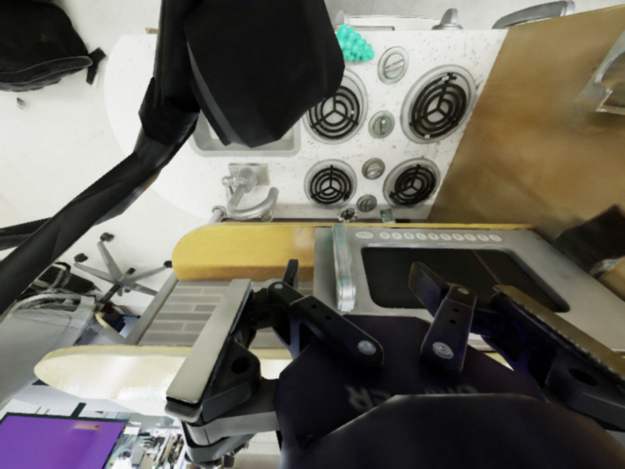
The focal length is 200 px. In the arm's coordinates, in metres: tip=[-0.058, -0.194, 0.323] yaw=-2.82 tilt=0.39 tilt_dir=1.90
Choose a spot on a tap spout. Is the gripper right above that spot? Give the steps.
Tap spout: at (273, 199)
Where the gripper would land: (331, 141)
Error right in the picture: about -0.109 m
Error up in the picture: about -0.063 m
Picture right, in the arm's axes = (cos(yaw), sin(yaw)) = (cos(-2.82), sin(-2.82)) = (-0.949, -0.316)
Picture up, in the arm's axes = (-sin(yaw), cos(yaw)) = (0.316, -0.949)
Move = error right * picture right + error up * picture up = -0.109 * (-0.949, -0.316) + (-0.063) * (0.316, -0.949) = (0.084, 0.094) m
Target = tip + move = (-0.058, -0.194) + (0.084, 0.094) = (0.026, -0.100) m
Distance to move = sqrt(0.084^2 + 0.094^2) = 0.126 m
Lined up (within 0.02 m)? 0.126 >= 0.02, so no
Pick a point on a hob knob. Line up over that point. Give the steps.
Hob knob: at (391, 69)
Where the gripper would land: (331, 141)
Error right in the picture: about 0.095 m
Error up in the picture: about 0.122 m
Picture right, in the arm's axes = (cos(yaw), sin(yaw)) = (cos(-2.82), sin(-2.82)) = (-0.949, -0.316)
Picture up, in the arm's axes = (-sin(yaw), cos(yaw)) = (0.316, -0.949)
Move = error right * picture right + error up * picture up = 0.095 * (-0.949, -0.316) + 0.122 * (0.316, -0.949) = (-0.052, -0.146) m
Target = tip + move = (-0.058, -0.194) + (-0.052, -0.146) = (-0.110, -0.340) m
Distance to move = sqrt((-0.052)^2 + (-0.146)^2) = 0.155 m
Lined up to begin with (within 0.02 m)? 0.155 >= 0.02, so no
